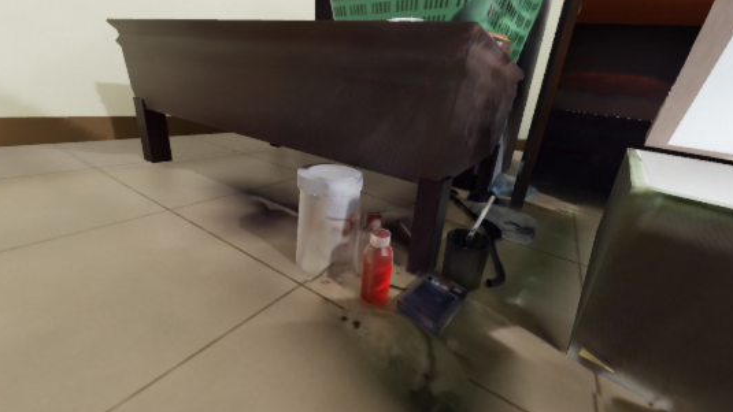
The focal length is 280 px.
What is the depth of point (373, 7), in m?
0.67
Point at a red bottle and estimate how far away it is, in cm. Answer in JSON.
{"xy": [377, 259], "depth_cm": 40.6}
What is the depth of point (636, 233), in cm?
31.6
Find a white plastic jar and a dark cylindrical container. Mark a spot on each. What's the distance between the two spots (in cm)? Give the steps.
White plastic jar: at (318, 197), depth ~ 44.3 cm
Dark cylindrical container: at (461, 266), depth ~ 48.0 cm
Offset in the image plane ~ 26.1 cm
Depth offset = 48.0 - 44.3 = 3.7 cm
Straight-line distance = sqrt(offset in the image plane**2 + depth offset**2) = sqrt(26.1**2 + 3.7**2) = 26.4 cm
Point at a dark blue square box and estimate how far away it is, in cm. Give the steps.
Position in the image: (430, 300)
Edge pixels: (412, 285), (454, 314)
Span in the image = sqrt((454 - 412)**2 + (314 - 285)**2) = 51 px
Real span ~ 8.0 cm
Depth = focal length * real span / span in the image = 280 * 8.0 / 51 = 43.9 cm
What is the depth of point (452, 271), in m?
0.49
